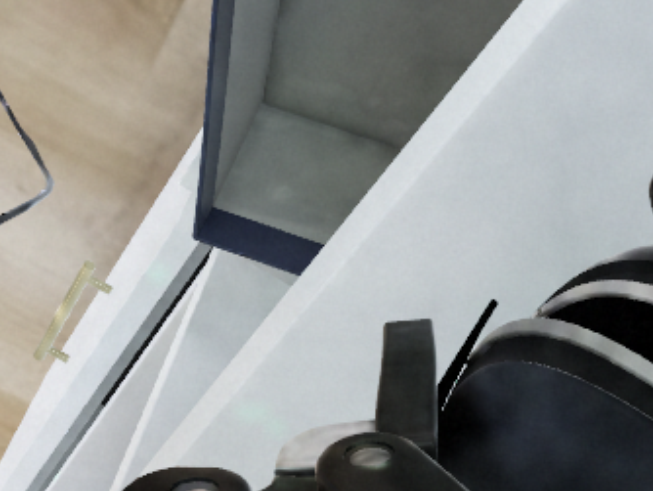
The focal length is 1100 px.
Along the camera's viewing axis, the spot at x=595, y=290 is 0.140m out.
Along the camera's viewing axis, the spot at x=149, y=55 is 1.017m out.
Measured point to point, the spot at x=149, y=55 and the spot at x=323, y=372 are 0.723m apart.
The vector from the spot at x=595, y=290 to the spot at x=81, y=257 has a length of 1.091m.
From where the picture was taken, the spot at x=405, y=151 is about 0.315m away.
